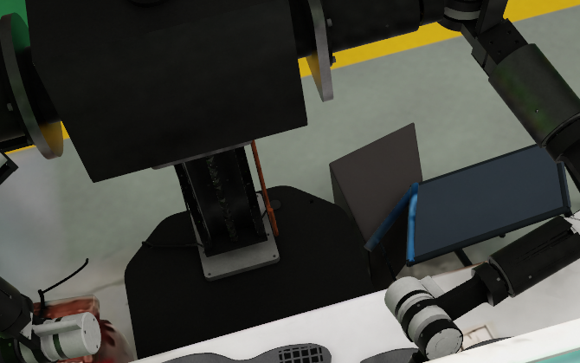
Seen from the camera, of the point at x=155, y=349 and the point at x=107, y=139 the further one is the point at x=155, y=349.
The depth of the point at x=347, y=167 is 2.18 m.
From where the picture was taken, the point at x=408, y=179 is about 2.13 m away.
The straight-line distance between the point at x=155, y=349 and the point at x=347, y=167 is 0.64 m.
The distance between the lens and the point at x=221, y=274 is 1.98 m.
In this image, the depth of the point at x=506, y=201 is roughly 1.94 m.
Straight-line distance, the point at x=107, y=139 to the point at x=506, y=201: 0.99 m.
